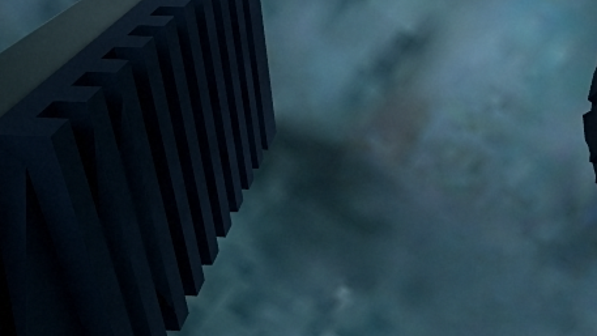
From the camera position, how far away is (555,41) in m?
0.137

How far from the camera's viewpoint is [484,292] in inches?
6.74

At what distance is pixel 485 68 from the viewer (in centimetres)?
14.4

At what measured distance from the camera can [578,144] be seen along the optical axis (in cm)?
14.7

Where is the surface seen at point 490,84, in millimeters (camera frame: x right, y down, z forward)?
(43, -19, 145)

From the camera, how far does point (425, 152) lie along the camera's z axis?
15.6 centimetres

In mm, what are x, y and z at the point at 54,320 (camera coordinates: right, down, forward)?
(-15, 9, 46)

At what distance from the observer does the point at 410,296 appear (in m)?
0.176

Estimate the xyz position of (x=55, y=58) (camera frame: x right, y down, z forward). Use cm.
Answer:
(-1.6, -0.8, 5.0)

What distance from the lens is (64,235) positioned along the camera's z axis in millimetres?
45

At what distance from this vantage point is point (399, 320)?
7.12 inches

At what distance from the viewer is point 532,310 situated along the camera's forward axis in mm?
171
